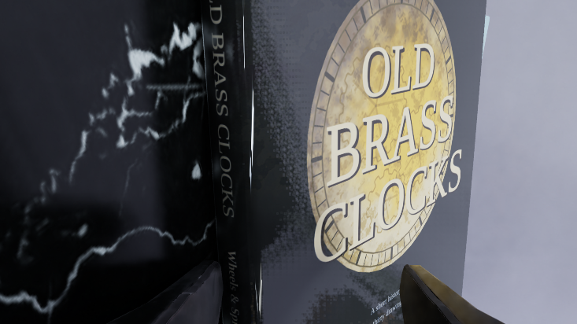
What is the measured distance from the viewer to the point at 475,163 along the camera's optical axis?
1.905 feet

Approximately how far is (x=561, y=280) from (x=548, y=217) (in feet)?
0.330

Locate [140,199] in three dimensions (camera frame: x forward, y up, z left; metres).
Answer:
(0.119, -0.009, 0.036)

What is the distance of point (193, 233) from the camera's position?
14.0cm

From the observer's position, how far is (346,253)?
171 millimetres

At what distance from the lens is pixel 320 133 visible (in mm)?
149

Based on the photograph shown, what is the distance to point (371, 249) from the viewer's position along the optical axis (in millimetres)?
183

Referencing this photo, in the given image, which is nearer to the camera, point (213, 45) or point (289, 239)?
point (213, 45)

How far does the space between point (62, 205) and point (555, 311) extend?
70.6cm

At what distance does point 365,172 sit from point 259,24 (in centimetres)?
7.0

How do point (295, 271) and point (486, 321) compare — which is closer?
point (486, 321)

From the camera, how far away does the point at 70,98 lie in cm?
9.7

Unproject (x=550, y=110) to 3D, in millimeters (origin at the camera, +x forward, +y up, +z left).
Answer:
(510, 54, -277)

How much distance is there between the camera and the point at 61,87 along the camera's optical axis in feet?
0.312

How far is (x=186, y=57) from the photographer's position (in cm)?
12.8

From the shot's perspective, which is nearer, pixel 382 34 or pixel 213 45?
pixel 213 45

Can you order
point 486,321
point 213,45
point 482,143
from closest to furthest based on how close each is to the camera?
point 486,321, point 213,45, point 482,143

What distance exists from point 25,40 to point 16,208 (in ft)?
0.100

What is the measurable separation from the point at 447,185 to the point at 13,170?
0.601 ft

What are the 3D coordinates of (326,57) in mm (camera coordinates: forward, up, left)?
(144, 31, -11)

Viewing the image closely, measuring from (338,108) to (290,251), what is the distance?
4.7cm

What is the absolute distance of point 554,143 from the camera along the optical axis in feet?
1.729

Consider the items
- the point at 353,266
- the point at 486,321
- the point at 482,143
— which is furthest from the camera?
the point at 482,143
